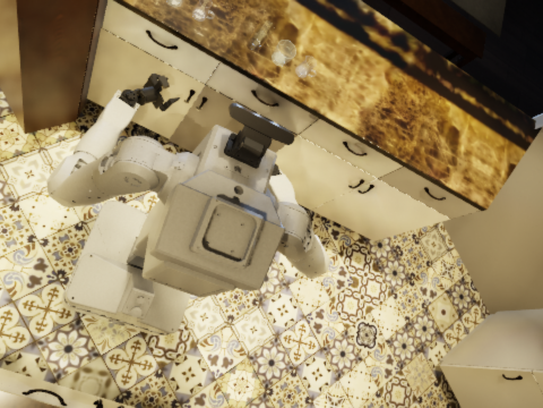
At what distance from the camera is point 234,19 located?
6.319 ft

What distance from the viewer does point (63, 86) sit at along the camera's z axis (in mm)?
2144

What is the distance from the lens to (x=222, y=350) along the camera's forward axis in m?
2.597

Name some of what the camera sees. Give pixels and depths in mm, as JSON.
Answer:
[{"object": "cabinet door", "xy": [379, 220], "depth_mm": 2749}, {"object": "clear glass tumbler", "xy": [285, 56], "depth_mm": 1962}, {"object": "white drawer", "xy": [360, 154], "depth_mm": 2145}]

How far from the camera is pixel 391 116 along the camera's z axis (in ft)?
7.047

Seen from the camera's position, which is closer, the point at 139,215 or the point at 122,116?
the point at 122,116

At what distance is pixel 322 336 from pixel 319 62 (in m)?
1.570

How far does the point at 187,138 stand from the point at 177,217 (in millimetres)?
1538

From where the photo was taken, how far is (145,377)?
2417 mm

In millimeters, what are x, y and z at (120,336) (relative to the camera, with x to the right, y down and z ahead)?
(-722, 632, 2416)

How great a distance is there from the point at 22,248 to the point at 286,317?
1379mm

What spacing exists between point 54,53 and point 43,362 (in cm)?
133.5

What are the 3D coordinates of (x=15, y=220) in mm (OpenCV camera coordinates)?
(-1180, 76, 2353)

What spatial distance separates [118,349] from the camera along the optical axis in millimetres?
2398

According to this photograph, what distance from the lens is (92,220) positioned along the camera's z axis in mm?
2489

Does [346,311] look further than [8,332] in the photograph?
Yes

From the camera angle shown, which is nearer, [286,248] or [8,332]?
[286,248]

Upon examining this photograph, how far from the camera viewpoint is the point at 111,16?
6.106 feet
